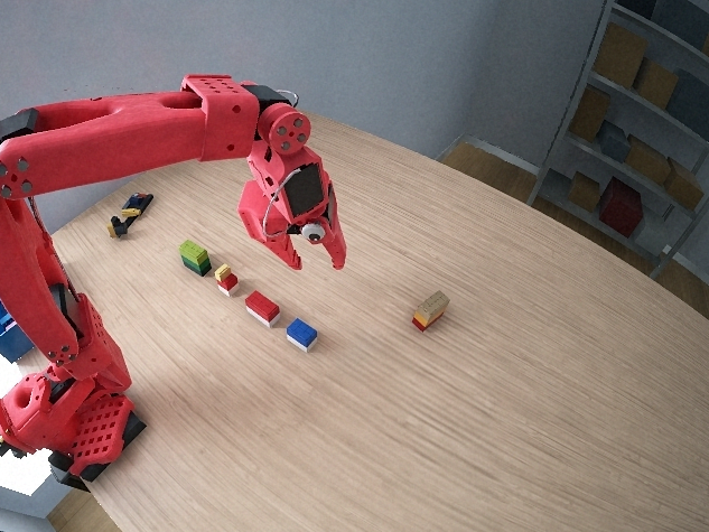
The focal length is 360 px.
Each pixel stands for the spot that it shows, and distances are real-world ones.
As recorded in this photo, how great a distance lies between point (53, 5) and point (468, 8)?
1.584 metres

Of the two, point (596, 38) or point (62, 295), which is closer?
point (62, 295)

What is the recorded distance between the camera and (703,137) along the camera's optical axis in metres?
1.029

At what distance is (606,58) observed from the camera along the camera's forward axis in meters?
1.179

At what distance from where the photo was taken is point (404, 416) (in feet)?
0.948

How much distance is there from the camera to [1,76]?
21.7 centimetres

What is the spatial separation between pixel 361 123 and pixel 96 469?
1.042 metres

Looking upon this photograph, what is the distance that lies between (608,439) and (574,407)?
5.8cm

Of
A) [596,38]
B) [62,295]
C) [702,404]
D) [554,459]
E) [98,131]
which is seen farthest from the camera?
[596,38]

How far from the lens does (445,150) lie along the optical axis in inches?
78.94

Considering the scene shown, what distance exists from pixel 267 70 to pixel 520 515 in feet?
2.507

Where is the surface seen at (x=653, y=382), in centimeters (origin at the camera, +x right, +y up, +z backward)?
(37.9, -14.7, -32.1)

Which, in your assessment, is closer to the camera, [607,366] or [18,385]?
[18,385]

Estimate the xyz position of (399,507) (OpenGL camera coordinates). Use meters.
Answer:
(0.035, -0.191, -0.234)

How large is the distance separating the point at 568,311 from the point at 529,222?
16.8 cm

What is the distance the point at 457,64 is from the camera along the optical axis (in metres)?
1.480

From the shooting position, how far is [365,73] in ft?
2.928

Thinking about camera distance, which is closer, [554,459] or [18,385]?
[18,385]

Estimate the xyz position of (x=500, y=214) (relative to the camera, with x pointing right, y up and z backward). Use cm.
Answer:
(21.9, 7.8, -50.2)

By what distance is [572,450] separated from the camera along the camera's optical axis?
0.268 metres

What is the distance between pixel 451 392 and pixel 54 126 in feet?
1.174

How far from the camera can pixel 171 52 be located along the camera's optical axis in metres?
0.414

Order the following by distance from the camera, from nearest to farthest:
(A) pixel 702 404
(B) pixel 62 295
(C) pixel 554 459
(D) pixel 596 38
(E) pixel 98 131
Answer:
(E) pixel 98 131, (B) pixel 62 295, (C) pixel 554 459, (A) pixel 702 404, (D) pixel 596 38
